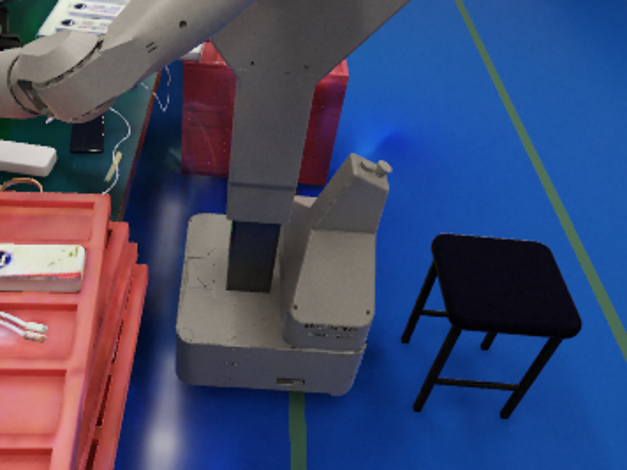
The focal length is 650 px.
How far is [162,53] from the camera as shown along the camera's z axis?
0.840 metres

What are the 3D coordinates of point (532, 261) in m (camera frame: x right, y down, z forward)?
(0.561, 0.068, 1.758)

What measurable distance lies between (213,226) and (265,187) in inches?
19.31

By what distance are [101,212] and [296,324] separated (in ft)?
2.354

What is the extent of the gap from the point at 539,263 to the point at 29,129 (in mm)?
1311

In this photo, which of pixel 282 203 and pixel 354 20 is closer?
pixel 354 20

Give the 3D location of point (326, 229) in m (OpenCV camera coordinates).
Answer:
(0.030, -0.013, 1.650)

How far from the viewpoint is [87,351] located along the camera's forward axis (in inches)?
31.74

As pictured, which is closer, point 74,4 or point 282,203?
point 282,203

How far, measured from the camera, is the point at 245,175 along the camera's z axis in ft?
4.767

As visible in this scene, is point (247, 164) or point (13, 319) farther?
point (247, 164)

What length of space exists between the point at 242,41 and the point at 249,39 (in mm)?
14

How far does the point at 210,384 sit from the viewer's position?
174.1 centimetres

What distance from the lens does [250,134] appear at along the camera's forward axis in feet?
4.524

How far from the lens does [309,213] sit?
5.560ft

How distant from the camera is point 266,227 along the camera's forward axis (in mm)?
1611

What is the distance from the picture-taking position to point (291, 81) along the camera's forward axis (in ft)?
4.263
